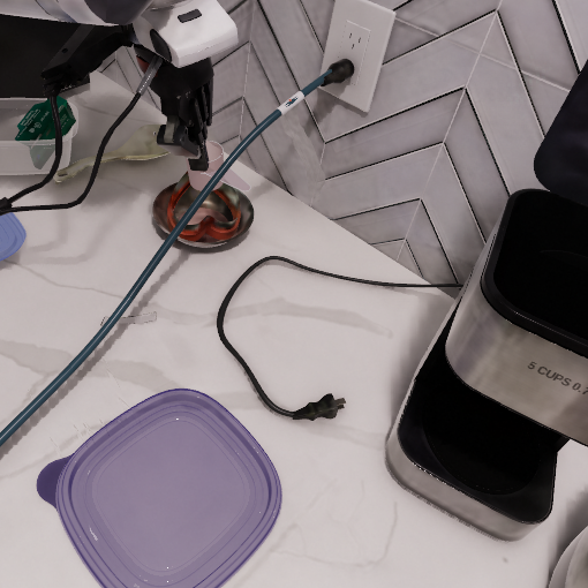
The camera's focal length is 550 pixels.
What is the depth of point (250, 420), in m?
0.547
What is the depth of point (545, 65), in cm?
51.8
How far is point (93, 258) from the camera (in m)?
0.676
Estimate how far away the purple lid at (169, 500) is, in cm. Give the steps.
Actual span ≈ 16.8 cm
Opposite edges: (113, 419), (225, 582)
Span in pixels = sqrt((225 - 113)^2 + (582 - 419)^2) = 198 px
Depth = focal length * actual span / span in pixels = 550 * 16.8 / 198 = 46.7 cm
